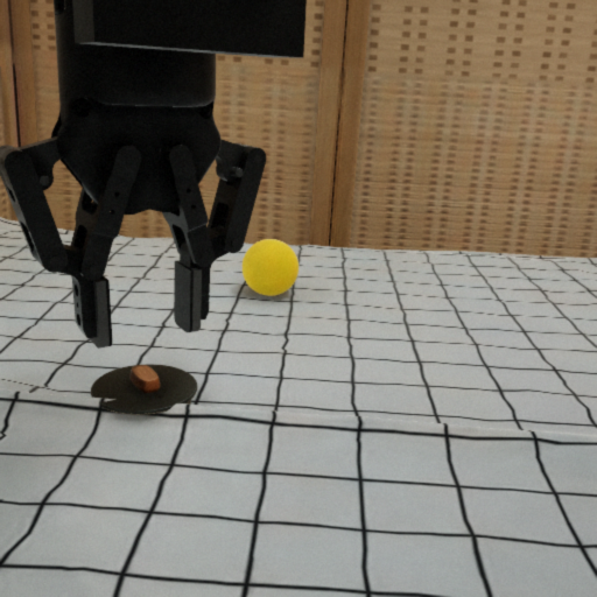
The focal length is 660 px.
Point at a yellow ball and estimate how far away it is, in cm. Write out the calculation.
Pixel: (267, 265)
Edge pixels: (242, 267), (298, 267)
Apparent size = 298 - 242 = 56 px
Physical size ≈ 4.8 cm
Depth = focal length * physical size / apparent size = 660 * 4.8 / 56 = 56.6 cm
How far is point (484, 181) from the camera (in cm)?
102.9
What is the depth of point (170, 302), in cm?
55.8
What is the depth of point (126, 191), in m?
0.322
